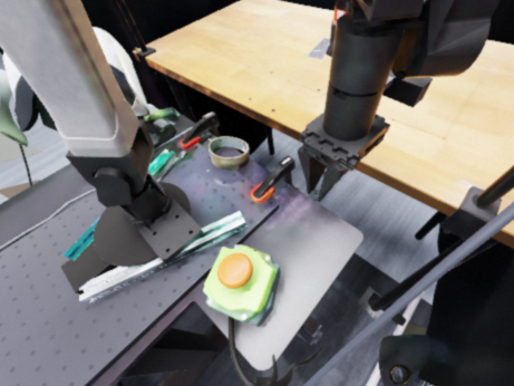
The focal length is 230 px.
- range to the stop button located at (255, 273) (centimeters): 28.7
- the stop button located at (255, 273) width, estimated (centimeters): 9.4
